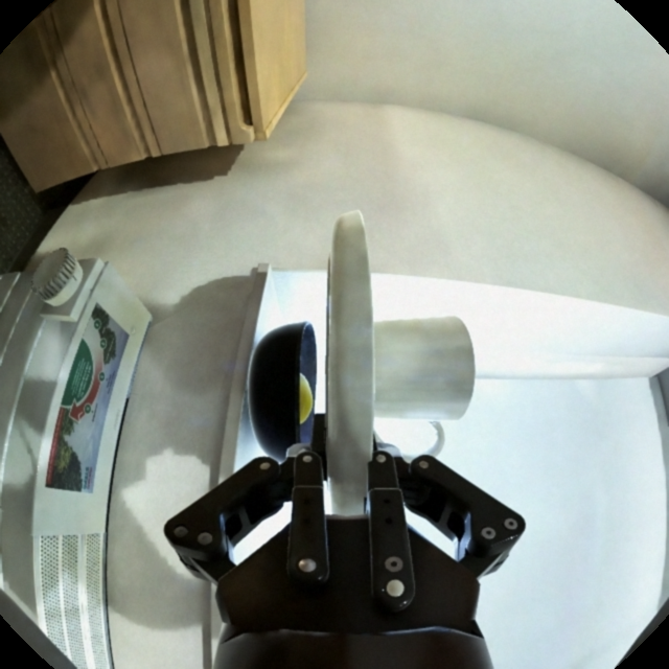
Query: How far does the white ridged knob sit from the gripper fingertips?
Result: I estimate 31.8 cm.
